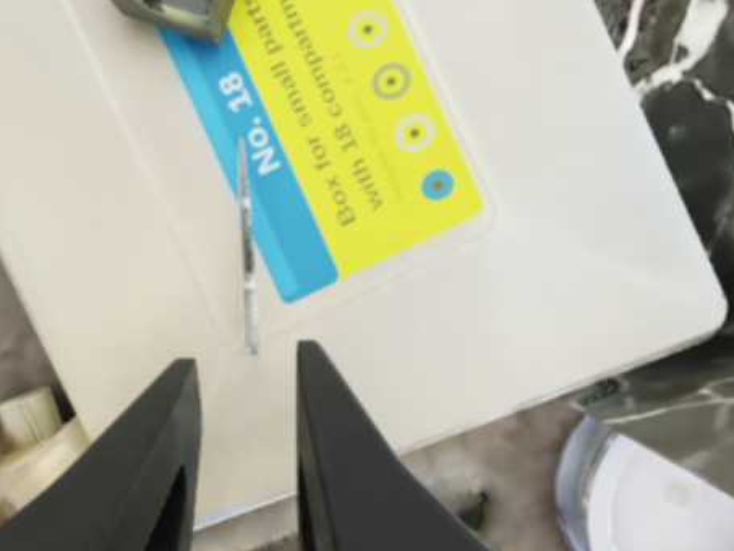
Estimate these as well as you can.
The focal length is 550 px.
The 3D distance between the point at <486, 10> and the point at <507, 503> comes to 5.9 inches.
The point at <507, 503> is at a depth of 7.6 inches.
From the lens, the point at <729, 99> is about 7.8 inches away.
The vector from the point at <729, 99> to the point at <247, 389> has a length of 7.2 inches.
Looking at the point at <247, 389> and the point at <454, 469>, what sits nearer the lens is the point at <247, 389>.
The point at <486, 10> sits 4.9 inches from the camera.
